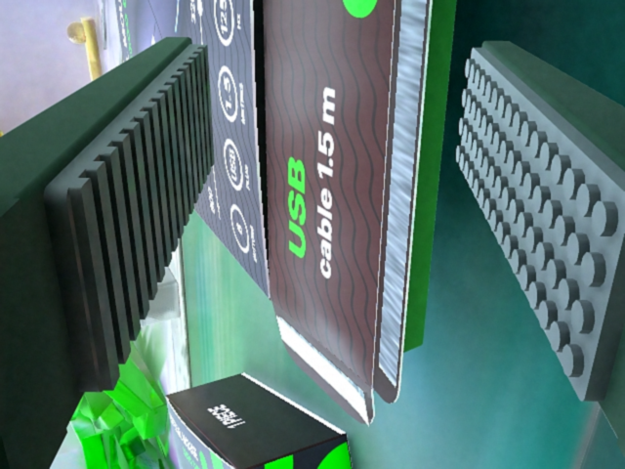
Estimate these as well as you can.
Lateral offset direction of the spot at pixel column 467, row 323 relative to the TCP: left or right?
right
wrist view, how much up or down to line the jaws with the spot at pixel column 467, row 323? Use inches. Number only. Positive means up.
-3.5
Hey, is the spot at pixel column 312, row 76 within 3 inches of your fingertips right now?
Yes.
how much do we translate the arm in the plane at right angles to the fingers to target the spot at pixel column 437, row 57
Use inches. Number only. Count right and up as positive.
(+0.9, +0.1)
How far past the fingertips, in the pointing direction, is the spot at pixel column 467, row 323? Use inches. Number only.
2.5
Is the spot at pixel column 437, row 57 beyond where the jaws end up after a 0.7 inches advance along their pointing direction?
Yes.
